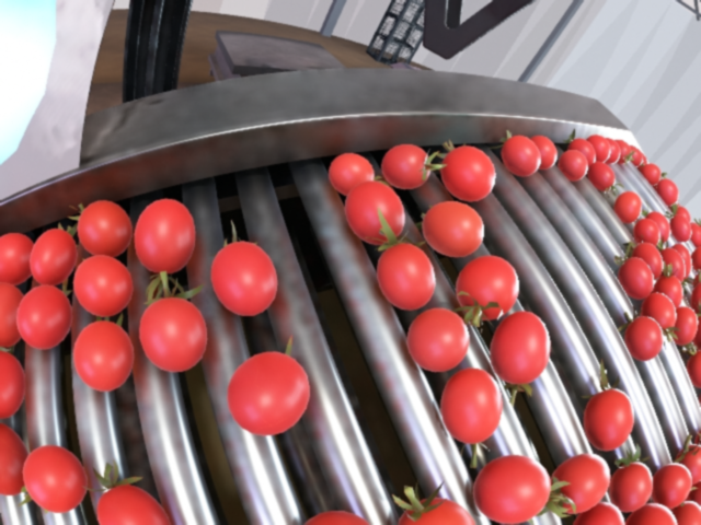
Is the spot at pixel (208, 369) out past 6 centimetres from the camera? Write 1 for yes and 0 for no.
Answer: 1
How big is the depth gap between the spot at pixel (687, 405) and the spot at pixel (153, 439)?
Answer: 3.1 centimetres
The cherry tomato at (128, 510) is how far from the camera?
Answer: 6.1 centimetres
What depth would a depth sensor at the camera report for the spot at pixel (354, 497)?
Answer: 9.0 centimetres
What's the distance from my viewpoint to the spot at pixel (200, 242)?
Answer: 13.5 centimetres
From where this photo was taken, how far away is the spot at pixel (289, 142)?
Answer: 15.2 centimetres
Quick one: depth of the spot at pixel (67, 179)?
Answer: 10.9 centimetres
Judging from the image, how far is the spot at pixel (153, 439) from the cherry tomato at (128, 510)?
Answer: 3.0 centimetres
